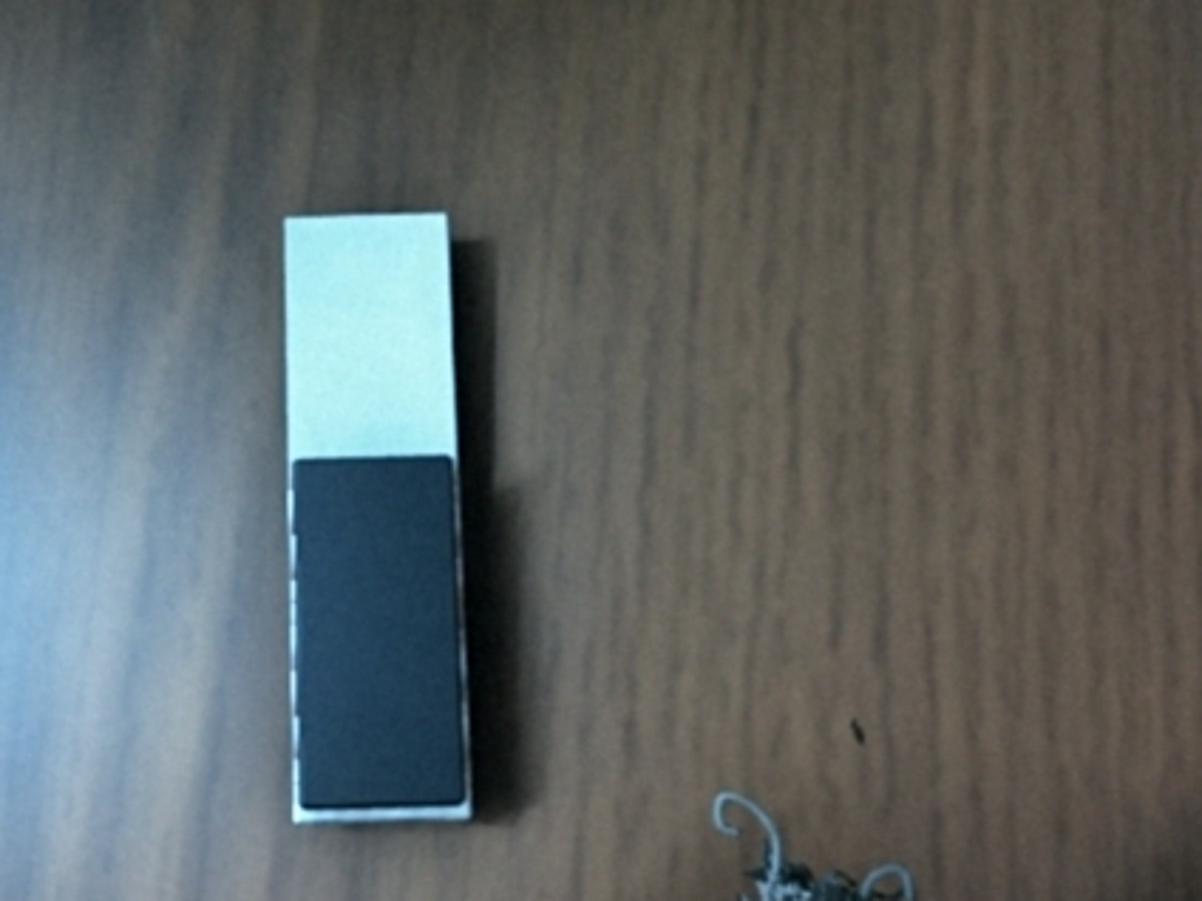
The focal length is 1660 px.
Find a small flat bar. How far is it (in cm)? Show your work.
Location: (361, 494)
Endpoints: (365, 215), (382, 821)
Span in pixels = sqrt((382 - 365)^2 + (821 - 215)^2) = 606 px
Physical span: about 6.2 cm
Distance from the camera = focal length * physical span / span in pixels = 1660 * 6.2 / 606 = 17.0 cm
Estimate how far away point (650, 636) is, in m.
0.171
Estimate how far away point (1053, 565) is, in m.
0.173
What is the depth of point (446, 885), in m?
0.166
